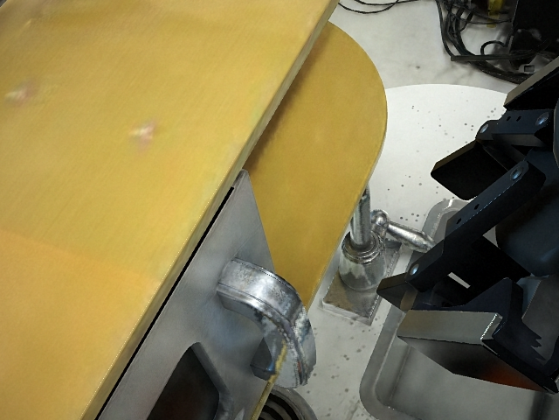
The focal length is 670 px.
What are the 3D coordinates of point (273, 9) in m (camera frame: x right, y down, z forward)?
(-0.002, -0.088, 0.295)

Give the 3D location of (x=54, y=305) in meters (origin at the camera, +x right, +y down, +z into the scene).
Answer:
(-0.076, 0.032, 0.228)

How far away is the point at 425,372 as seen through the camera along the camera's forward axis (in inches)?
27.23

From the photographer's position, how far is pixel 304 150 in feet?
1.554

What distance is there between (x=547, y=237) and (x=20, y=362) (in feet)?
0.561

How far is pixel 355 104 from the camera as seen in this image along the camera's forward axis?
1.609 ft

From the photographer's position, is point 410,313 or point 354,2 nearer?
point 410,313

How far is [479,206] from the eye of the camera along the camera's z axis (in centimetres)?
22.7

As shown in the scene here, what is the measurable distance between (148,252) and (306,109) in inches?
11.08

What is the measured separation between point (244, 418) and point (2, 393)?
0.582ft

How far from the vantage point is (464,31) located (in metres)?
1.640

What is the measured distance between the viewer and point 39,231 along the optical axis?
9.68 inches

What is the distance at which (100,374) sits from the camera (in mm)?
212

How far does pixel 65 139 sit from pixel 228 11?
91 millimetres

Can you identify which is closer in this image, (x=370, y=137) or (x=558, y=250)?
(x=558, y=250)

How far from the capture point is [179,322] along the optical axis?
252 millimetres

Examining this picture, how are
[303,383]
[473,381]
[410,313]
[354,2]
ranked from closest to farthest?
[410,313]
[303,383]
[473,381]
[354,2]

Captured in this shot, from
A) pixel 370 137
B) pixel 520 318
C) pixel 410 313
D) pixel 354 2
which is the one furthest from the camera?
pixel 354 2

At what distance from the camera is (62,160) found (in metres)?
0.263

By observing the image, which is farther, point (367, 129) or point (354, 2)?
point (354, 2)

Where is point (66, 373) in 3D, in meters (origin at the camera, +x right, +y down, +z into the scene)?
(-0.068, 0.052, 0.214)

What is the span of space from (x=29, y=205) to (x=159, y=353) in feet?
0.244

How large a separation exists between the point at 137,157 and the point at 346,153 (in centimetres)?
23.2
